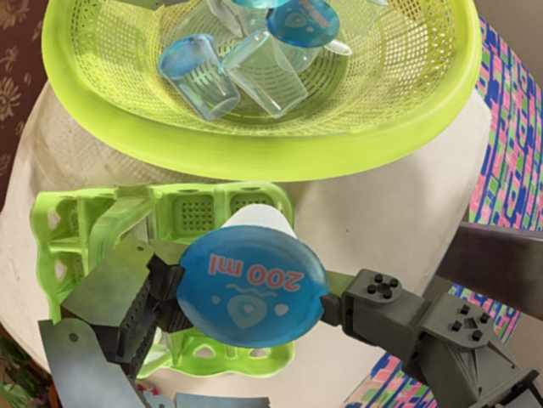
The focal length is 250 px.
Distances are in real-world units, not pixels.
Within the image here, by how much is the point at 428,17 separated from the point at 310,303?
0.257 m

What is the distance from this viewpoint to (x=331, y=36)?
18.6 centimetres

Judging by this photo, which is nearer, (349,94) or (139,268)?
(139,268)

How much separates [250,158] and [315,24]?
17.2 centimetres

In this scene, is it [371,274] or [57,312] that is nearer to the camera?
[371,274]

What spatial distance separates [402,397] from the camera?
1.207 m

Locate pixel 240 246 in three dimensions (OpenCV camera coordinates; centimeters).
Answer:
(-1.2, 1.7, 9.8)

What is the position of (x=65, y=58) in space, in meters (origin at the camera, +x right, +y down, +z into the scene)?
(-0.129, -0.091, 0.098)

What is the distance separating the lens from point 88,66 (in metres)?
0.126

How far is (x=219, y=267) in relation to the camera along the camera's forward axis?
10.1 cm

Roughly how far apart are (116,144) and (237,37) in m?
0.236

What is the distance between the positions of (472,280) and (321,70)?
512mm

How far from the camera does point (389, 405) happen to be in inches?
47.27

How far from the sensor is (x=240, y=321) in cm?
10.9

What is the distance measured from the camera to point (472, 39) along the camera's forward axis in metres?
0.110

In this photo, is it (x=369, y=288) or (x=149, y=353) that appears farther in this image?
(x=149, y=353)

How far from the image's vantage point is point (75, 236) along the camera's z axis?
25.2 cm
